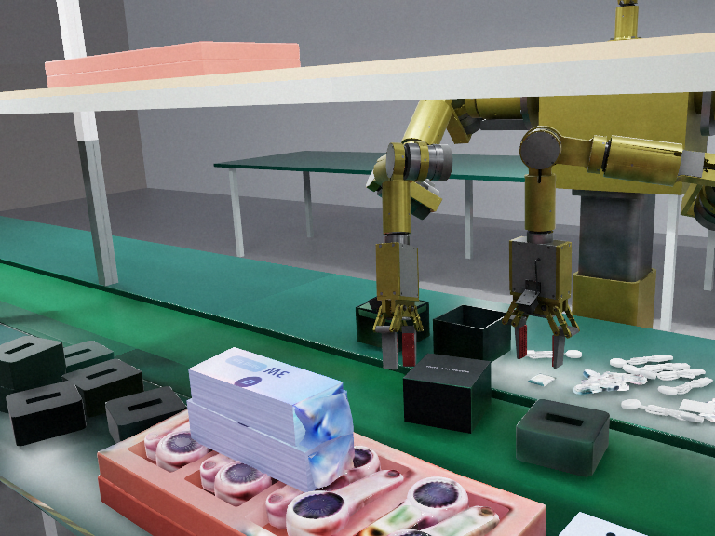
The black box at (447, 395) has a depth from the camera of 103.9 centimeters.
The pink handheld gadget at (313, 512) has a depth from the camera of 70.8 centimeters.
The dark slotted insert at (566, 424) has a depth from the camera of 94.8 centimeters.
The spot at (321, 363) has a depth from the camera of 133.5 centimeters.
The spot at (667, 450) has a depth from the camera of 96.3 centimeters.
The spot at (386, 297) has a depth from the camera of 111.7 centimeters.
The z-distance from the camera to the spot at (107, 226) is 190.4 centimeters.
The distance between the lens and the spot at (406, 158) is 115.7 centimeters.
